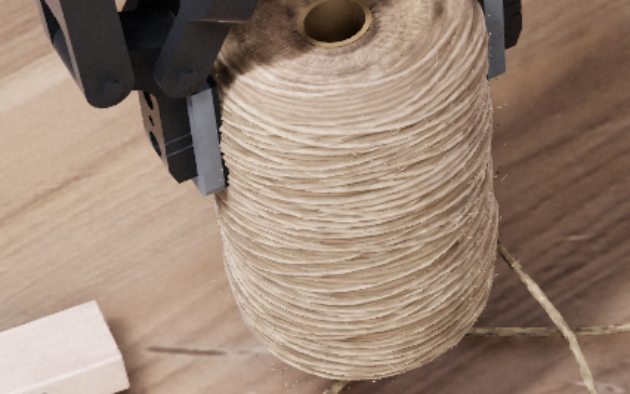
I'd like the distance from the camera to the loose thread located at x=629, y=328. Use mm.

829 millimetres

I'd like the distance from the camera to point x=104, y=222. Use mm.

872 millimetres

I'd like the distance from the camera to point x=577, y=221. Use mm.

859 millimetres

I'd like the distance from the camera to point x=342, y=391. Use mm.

825 millimetres

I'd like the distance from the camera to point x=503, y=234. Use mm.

858 millimetres

